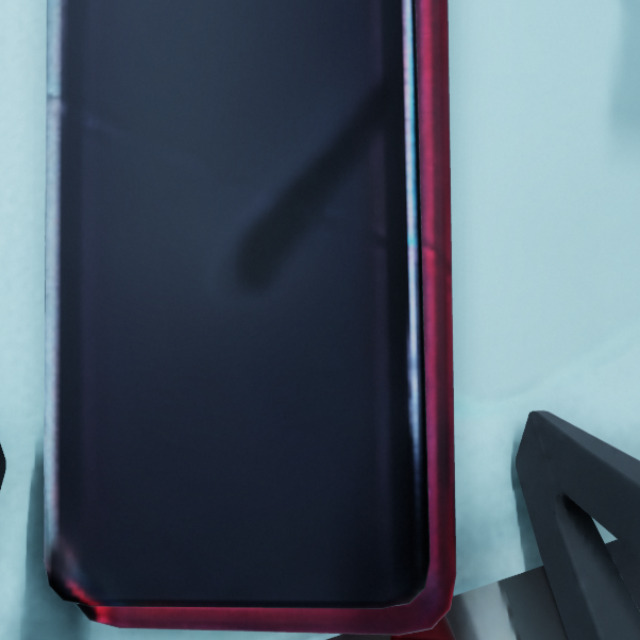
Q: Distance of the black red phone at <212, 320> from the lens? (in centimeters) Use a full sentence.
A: The distance from the camera to the black red phone at <212, 320> comes out to 12 cm.
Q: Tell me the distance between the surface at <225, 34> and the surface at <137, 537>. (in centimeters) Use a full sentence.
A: The direct distance between the surface at <225, 34> and the surface at <137, 537> works out to 10 cm.
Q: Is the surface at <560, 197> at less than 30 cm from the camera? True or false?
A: True
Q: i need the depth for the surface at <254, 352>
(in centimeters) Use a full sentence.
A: The distance from the camera to the surface at <254, 352> is 12 cm.
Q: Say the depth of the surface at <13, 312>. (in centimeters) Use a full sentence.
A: The surface at <13, 312> has a depth from the camera of 12 cm.
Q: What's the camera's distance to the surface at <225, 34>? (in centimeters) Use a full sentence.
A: From where the picture was taken, the surface at <225, 34> is about 12 cm away.
